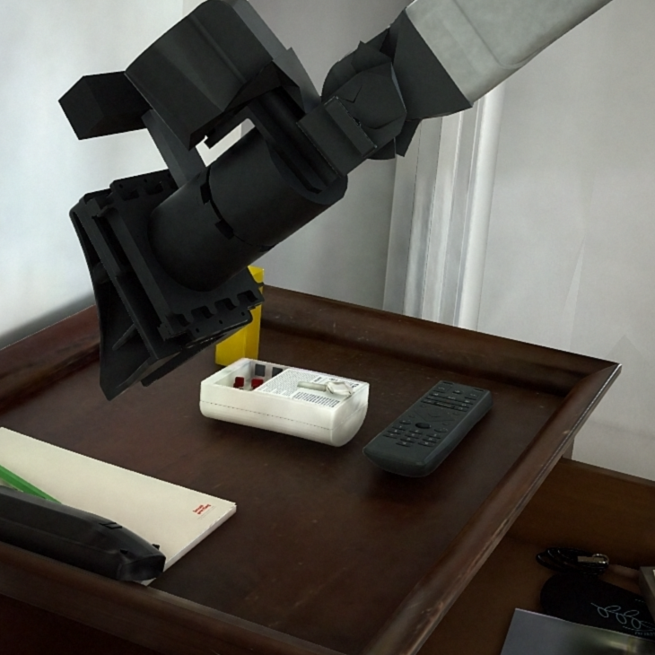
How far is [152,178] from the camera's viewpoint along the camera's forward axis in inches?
29.76

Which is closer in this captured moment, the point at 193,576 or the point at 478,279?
the point at 193,576

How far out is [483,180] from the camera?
7.027 ft

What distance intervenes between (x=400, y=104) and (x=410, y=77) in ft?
0.046

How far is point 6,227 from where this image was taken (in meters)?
1.048

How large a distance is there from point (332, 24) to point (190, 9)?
1067 millimetres

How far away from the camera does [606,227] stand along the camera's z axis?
2.138 m

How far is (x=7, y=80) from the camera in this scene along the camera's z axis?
101.0 cm

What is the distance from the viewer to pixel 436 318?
2.175 m

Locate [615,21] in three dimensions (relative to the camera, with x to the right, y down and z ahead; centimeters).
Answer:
(44.6, -47.6, 203.8)

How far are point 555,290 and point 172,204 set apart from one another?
156.3 centimetres

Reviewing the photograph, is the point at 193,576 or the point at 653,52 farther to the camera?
the point at 653,52

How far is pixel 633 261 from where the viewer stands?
2.134 meters

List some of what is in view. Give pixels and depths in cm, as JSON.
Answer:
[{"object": "white rectangular box", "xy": [336, 420], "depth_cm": 92.8}, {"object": "dark grey remote control", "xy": [458, 404], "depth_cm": 99.7}, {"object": "long black bar", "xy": [53, 522], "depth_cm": 74.6}]

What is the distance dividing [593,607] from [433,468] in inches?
7.05

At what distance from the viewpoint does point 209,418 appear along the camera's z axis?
3.248 feet

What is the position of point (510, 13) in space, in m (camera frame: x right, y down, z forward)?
(0.087, -0.148, 0.621)
